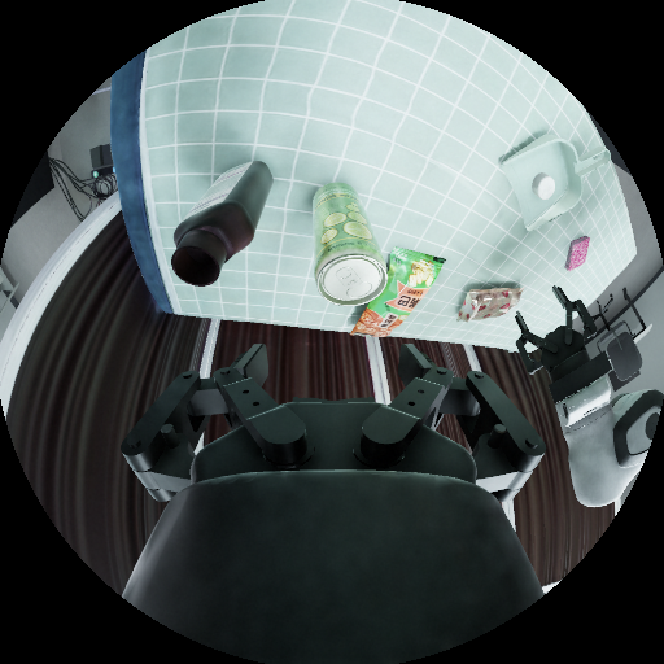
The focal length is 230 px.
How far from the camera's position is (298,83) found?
12.9cm

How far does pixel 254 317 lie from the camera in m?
0.424

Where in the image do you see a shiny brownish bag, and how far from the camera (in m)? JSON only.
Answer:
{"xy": [476, 306], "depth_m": 0.384}

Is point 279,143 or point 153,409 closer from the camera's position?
point 153,409

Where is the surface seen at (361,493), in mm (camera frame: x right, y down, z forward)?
(3, 17, 21)

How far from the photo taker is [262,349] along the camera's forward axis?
0.136 m

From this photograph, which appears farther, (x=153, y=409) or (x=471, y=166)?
(x=471, y=166)

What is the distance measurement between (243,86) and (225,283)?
11.38 inches

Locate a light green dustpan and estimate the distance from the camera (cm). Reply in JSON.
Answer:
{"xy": [515, 173], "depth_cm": 19.2}

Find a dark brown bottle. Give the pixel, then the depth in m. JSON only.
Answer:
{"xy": [237, 192], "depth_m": 0.141}

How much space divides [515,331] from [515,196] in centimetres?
48.1

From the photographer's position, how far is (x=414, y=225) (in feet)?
0.928

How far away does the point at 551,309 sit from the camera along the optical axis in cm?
46.9

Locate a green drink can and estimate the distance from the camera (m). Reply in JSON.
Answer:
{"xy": [343, 236], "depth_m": 0.160}

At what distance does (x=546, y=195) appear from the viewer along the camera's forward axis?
194 mm

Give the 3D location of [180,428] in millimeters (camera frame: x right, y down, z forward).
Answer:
(-58, 37, 71)

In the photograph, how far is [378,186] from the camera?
0.236 meters

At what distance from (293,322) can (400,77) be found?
16.60 inches

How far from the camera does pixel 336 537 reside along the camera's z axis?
0.015 metres

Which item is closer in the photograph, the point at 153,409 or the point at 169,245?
the point at 153,409

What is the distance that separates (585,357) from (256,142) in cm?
48.4
